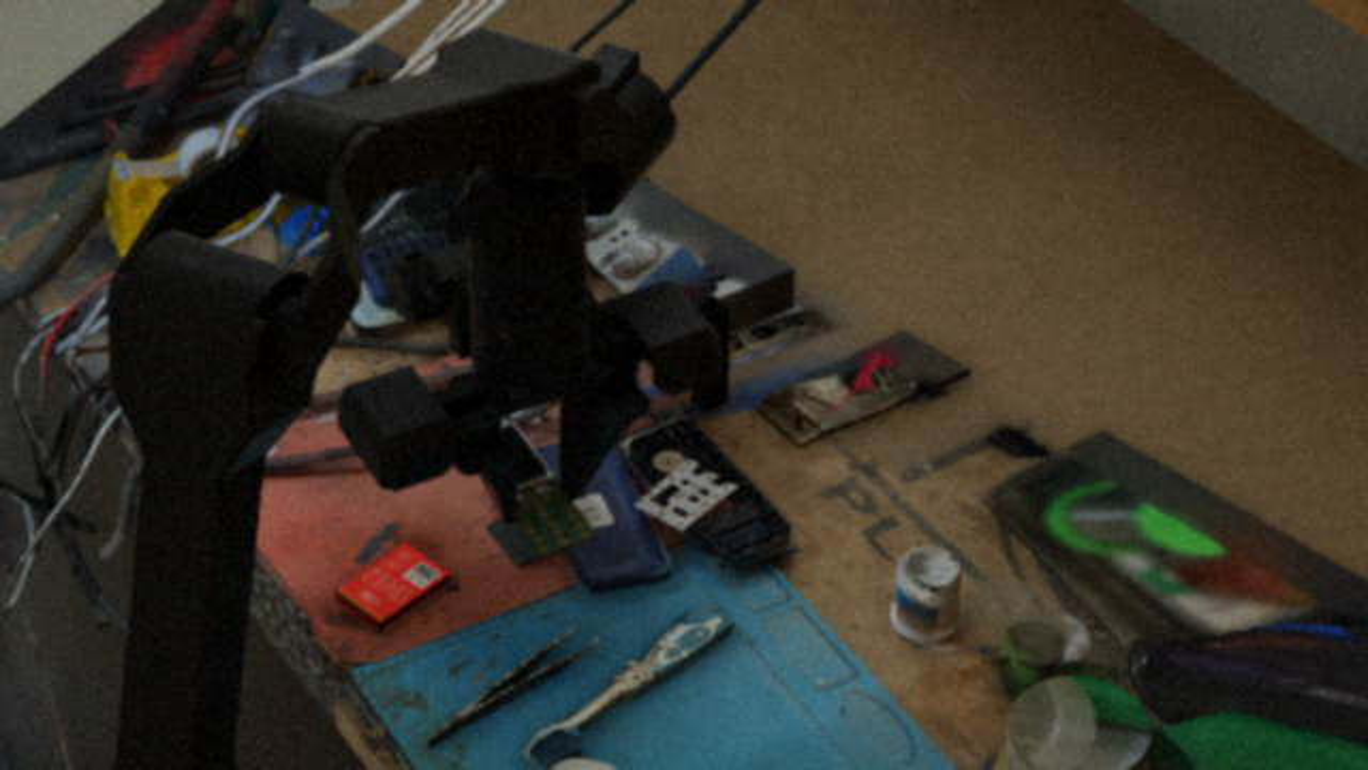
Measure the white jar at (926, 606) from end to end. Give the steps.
Physical size ≈ 5.3 cm
Edge pixels: (926, 545), (926, 648)
Apparent size = 648 − 545 = 103 px
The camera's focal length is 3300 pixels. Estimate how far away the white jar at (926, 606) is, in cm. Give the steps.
Depth = focal length × physical size / apparent size = 3300 × 5.3 / 103 = 169.8 cm
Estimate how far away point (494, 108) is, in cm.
144.8
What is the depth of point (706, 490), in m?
1.774
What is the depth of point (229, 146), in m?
1.945
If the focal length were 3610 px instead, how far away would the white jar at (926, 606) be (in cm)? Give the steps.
Depth = focal length × physical size / apparent size = 3610 × 5.3 / 103 = 185.8 cm
